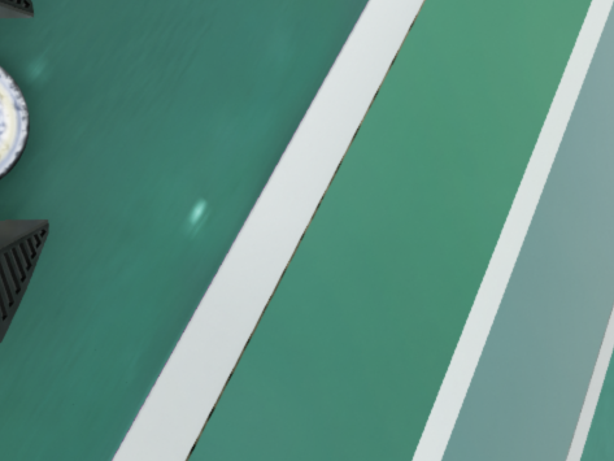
From the lens, the spot at pixel (364, 317) is about 378 mm away.
The depth at the spot at pixel (373, 198) is 370 mm.
Measured from the camera, the closer of the spot at pixel (168, 4) and the spot at pixel (4, 298) is the spot at pixel (4, 298).
Between the spot at pixel (417, 16) and the spot at pixel (24, 208), the object deeper in the scene is the spot at pixel (417, 16).
The estimated distance from the spot at pixel (24, 208) to the spot at pixel (373, 198) is 208 mm.
